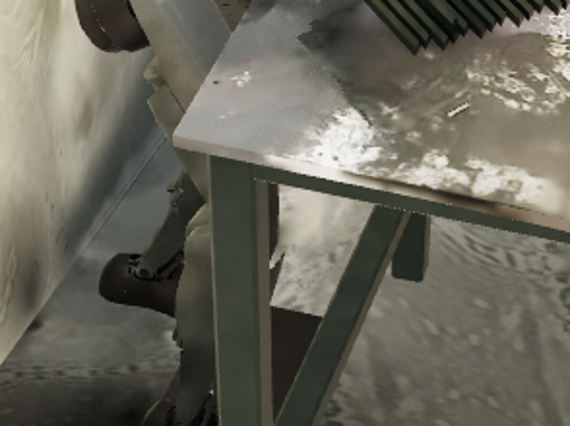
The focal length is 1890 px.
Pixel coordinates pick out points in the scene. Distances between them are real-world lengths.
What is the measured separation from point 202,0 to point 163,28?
2.34 inches

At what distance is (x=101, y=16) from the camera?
1.926 metres

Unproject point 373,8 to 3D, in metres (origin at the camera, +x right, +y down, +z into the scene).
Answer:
(0.083, -0.192, 1.770)

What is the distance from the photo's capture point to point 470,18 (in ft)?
5.726

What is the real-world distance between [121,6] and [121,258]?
65.4 centimetres

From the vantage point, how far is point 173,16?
1906mm

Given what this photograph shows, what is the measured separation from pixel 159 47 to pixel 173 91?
0.172 feet

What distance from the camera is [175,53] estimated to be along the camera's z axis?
1.920m

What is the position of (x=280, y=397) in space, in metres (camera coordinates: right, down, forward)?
(-0.006, 0.233, 2.401)

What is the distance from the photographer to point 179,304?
84.54 inches

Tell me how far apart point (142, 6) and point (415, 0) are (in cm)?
29.6

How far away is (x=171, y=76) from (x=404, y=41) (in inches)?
12.05

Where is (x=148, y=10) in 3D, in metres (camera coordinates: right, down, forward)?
(-0.137, -0.203, 1.904)

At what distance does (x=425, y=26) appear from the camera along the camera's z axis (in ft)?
5.713

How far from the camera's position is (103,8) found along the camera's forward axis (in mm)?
1923

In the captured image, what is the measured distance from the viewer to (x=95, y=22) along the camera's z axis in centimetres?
193.8

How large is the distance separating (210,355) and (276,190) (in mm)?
239

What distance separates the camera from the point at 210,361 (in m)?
2.181
